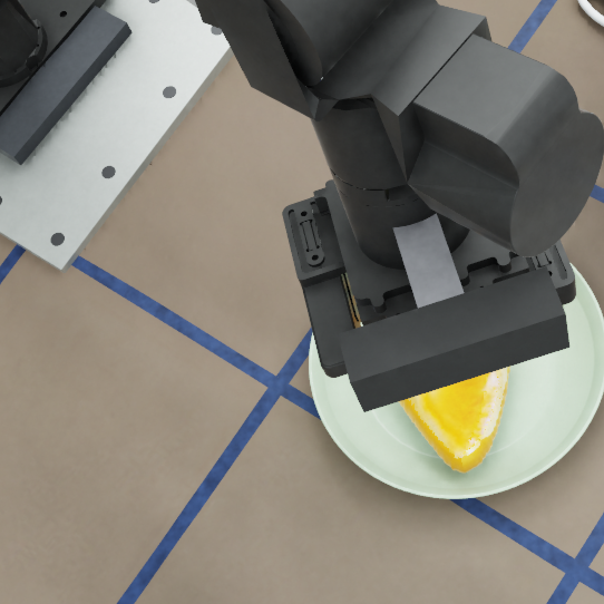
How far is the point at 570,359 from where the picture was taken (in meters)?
0.703

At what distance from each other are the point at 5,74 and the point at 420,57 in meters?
0.548

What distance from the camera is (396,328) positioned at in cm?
44.1

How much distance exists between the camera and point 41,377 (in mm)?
790

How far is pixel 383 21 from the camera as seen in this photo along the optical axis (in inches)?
16.04

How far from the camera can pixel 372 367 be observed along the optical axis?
1.423 feet

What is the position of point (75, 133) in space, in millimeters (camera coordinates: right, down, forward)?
(-176, -130, 862)

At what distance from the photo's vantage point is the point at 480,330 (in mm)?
429

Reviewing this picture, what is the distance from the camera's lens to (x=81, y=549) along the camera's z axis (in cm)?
72.8

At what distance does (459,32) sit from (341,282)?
169 millimetres

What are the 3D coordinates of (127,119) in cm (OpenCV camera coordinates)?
(-13.5, -14.0, 85.7)

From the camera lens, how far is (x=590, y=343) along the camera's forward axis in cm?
69.4

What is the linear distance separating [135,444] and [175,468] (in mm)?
36

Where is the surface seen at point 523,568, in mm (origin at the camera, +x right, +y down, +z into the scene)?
(139, 168, 661)

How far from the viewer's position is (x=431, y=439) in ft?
2.216

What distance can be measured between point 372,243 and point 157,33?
0.459 meters
